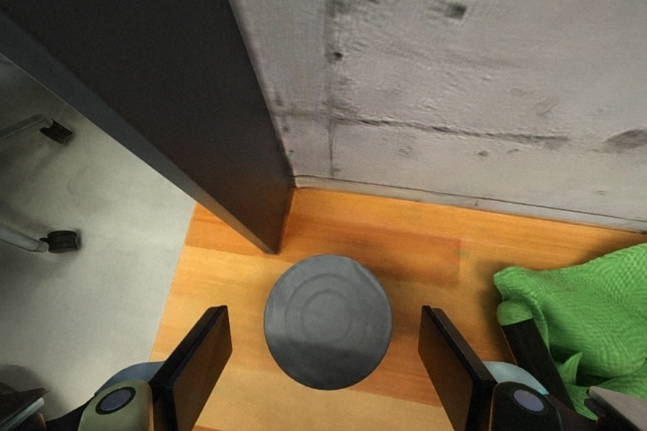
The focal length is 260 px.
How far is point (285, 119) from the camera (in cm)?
10.7
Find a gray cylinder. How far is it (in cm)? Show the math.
Pixel: (317, 306)
Edges: (281, 275), (374, 369)
Size in the image = √((374 − 281)² + (369 − 275)²) = 132 px
Real size ≈ 4.2 cm
Distance = focal length × real size / size in the image = 260 × 4.2 / 132 = 8.3 cm
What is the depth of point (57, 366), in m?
0.685
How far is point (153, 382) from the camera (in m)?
0.064
